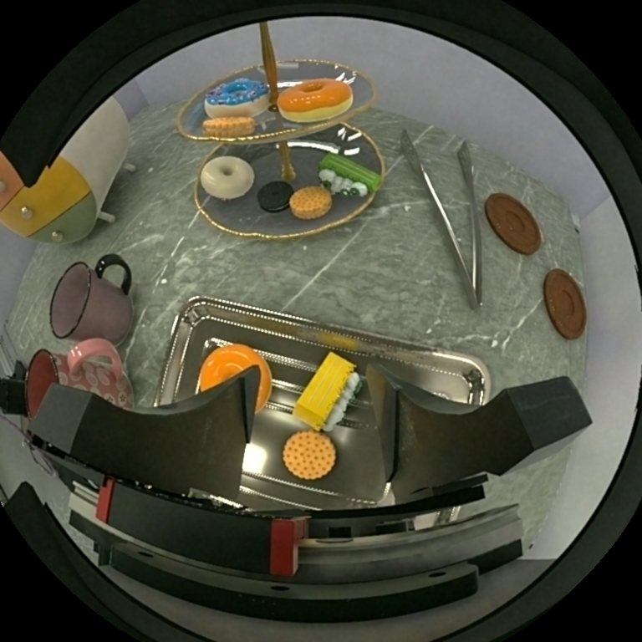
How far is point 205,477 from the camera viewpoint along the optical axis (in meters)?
0.073

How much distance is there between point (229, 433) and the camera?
0.101m

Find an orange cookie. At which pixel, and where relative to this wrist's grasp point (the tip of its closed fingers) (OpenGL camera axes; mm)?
[313, 463], offset (-3, -105, -63)

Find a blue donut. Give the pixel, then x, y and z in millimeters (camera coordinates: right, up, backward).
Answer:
(255,103), at (-62, 205, -171)

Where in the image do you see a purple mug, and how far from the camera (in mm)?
(92, 310), 184 mm

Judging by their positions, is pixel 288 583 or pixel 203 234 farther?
pixel 203 234

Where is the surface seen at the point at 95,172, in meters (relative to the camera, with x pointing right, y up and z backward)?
(-0.315, 0.207, -0.210)

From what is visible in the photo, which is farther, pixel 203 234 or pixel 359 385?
pixel 203 234

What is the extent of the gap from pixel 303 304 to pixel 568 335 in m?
0.360

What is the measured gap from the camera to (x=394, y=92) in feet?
1.009

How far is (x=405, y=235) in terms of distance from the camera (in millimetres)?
277

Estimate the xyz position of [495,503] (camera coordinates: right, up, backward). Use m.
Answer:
(0.204, -0.214, -0.192)

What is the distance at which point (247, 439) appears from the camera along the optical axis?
121mm

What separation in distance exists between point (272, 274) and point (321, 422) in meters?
0.160

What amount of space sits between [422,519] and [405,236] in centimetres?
31.8

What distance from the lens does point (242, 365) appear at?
0.213m

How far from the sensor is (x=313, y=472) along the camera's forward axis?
0.202 meters

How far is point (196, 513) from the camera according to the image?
23mm

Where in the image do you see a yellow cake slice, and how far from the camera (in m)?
[326, 398], 0.197 m

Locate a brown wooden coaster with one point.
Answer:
[561,295]

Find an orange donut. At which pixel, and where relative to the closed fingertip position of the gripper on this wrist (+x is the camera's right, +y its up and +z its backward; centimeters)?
[322,94], offset (0.5, 21.0, -0.9)

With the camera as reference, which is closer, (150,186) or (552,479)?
(552,479)

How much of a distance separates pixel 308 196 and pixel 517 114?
0.401 meters
